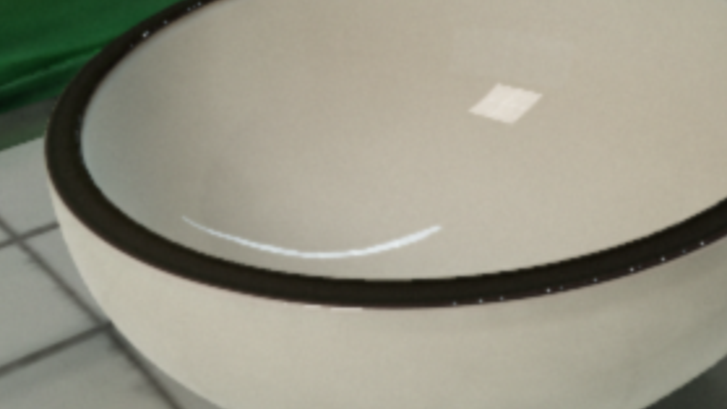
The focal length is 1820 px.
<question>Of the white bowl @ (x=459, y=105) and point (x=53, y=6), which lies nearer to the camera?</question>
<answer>the white bowl @ (x=459, y=105)</answer>
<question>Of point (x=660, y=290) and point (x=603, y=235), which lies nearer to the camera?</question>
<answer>point (x=660, y=290)</answer>
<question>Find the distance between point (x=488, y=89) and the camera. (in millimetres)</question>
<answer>309 millimeters</answer>
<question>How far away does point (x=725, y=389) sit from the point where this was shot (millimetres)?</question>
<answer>280 millimeters</answer>
